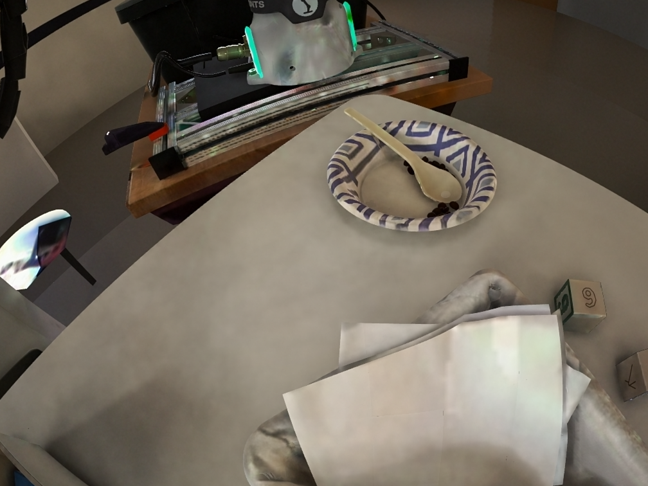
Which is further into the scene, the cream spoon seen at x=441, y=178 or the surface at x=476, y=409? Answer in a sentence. Comparing how far the cream spoon seen at x=441, y=178 and the surface at x=476, y=409 are from the camera, the farther is the cream spoon seen at x=441, y=178.
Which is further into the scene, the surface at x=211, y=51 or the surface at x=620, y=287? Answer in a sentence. Comparing how far the surface at x=211, y=51 and the surface at x=620, y=287 are from the camera, the farther is the surface at x=211, y=51.
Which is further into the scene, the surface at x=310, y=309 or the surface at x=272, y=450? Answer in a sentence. Comparing how far the surface at x=310, y=309 and the surface at x=272, y=450 are from the camera, the farther is the surface at x=310, y=309.
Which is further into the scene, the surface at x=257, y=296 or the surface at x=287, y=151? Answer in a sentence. Comparing how far the surface at x=257, y=296 and the surface at x=287, y=151 are from the camera, the farther is the surface at x=287, y=151.
